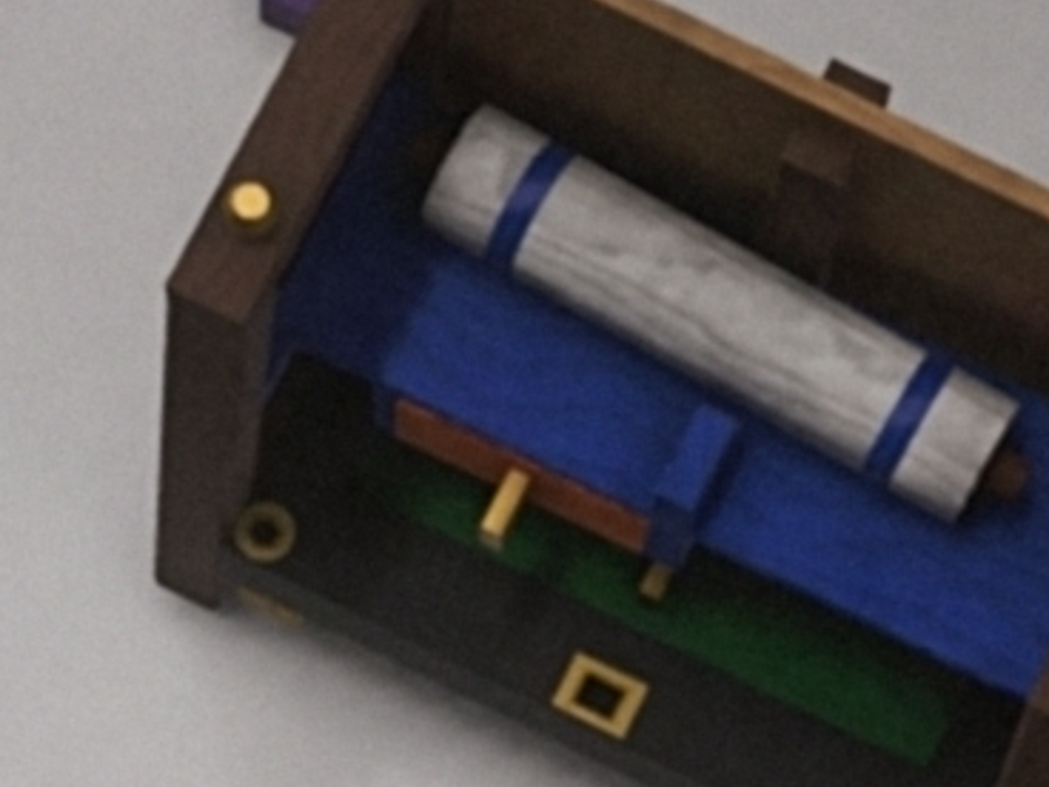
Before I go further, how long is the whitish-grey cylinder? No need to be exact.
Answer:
Around 13 cm.
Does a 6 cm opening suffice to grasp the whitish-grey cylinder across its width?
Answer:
Yes.
